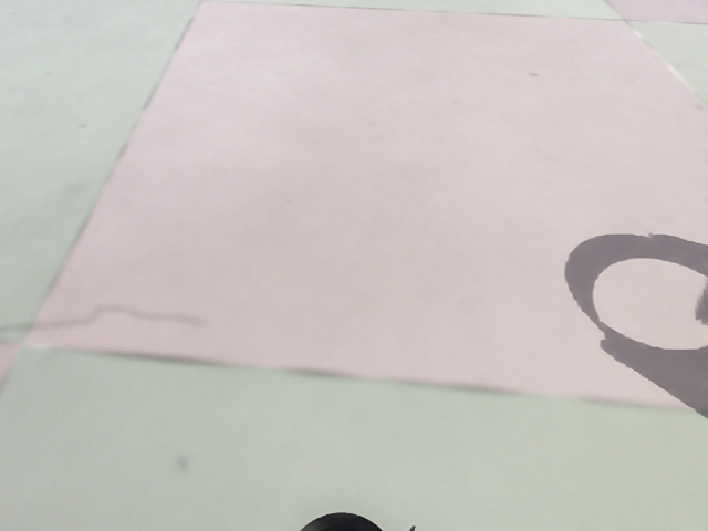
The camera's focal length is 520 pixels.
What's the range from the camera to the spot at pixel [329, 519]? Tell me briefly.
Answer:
Somewhere near 8 cm.
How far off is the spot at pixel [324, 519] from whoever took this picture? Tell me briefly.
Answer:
It's about 8 cm away.
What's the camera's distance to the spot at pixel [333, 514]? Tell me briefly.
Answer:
Approximately 8 cm.
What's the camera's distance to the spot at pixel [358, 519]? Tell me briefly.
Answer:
8 cm, roughly.
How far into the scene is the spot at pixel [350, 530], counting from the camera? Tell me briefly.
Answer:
8 cm or so.
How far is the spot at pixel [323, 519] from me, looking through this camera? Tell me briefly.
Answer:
I'd say 8 cm.
